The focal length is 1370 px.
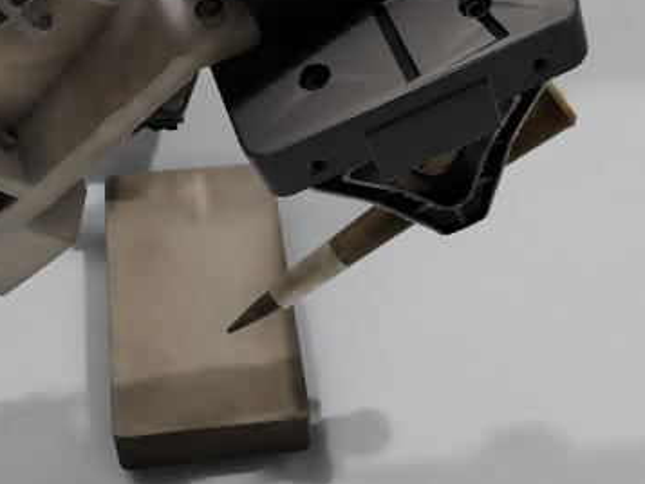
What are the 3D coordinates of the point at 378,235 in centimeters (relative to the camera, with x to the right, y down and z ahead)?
(1.4, -0.2, 33.8)

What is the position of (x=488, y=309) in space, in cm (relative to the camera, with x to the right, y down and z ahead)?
(5.0, 2.1, 41.3)

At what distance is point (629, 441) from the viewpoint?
1.246ft

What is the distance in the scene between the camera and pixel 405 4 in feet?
0.80

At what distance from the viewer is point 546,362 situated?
399 millimetres

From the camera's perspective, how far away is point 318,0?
0.24m

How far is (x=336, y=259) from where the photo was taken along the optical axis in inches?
13.44

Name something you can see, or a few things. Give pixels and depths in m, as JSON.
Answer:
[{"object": "brown handled chisel", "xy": [389, 223], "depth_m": 0.337}]

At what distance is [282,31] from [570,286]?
19.6 centimetres

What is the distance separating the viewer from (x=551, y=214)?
1.439 ft

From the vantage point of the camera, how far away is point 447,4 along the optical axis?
241mm

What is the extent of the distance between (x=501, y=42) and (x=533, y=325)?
0.616 ft

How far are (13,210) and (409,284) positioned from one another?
0.17 m

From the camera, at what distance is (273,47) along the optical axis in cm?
24.7
